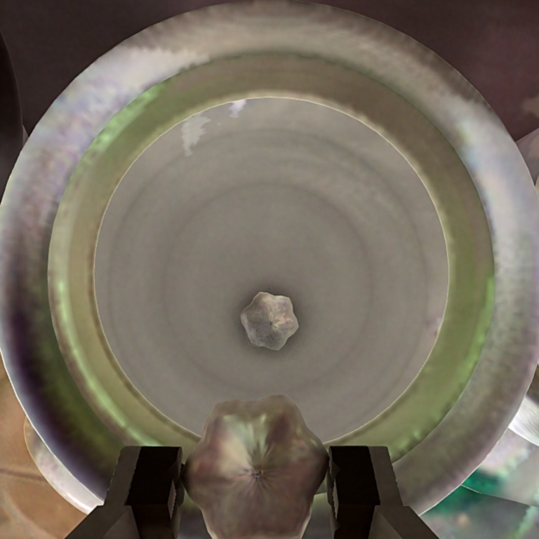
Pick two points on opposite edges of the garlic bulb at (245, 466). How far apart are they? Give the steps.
True size ≈ 3.6 cm
Endpoints: (183, 466), (328, 466)
Size in pixels = 328 − 183 = 145 px
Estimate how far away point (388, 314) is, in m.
0.316
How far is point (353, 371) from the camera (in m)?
0.313
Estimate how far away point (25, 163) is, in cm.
16.4
